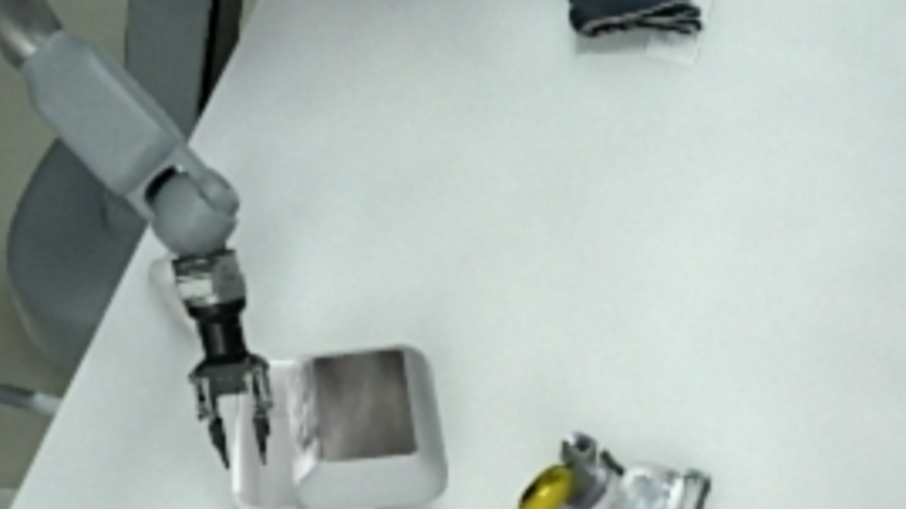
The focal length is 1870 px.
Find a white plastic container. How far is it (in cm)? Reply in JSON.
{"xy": [345, 443], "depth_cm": 210.3}
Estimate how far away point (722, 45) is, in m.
2.654
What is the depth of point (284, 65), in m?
2.656
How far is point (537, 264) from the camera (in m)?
2.426
